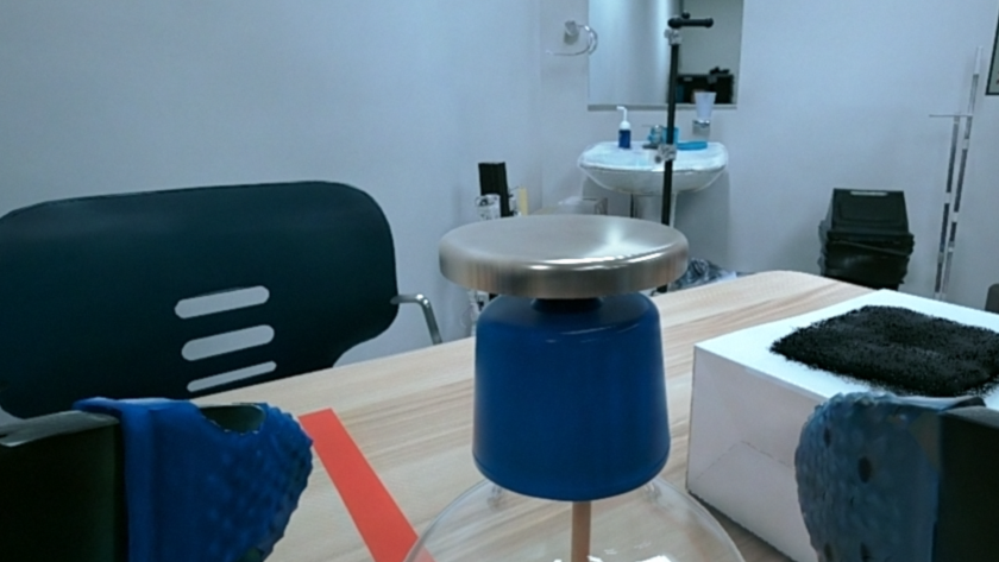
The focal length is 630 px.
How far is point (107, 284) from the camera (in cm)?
71.8
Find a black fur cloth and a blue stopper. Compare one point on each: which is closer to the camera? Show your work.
Black fur cloth: pixel (935, 343), depth: about 27.2 cm
Blue stopper: pixel (550, 348), depth: about 10.7 cm
Depths: 10.7 < 27.2
Closer to the camera: blue stopper
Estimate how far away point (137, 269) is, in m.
0.74
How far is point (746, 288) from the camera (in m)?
0.65
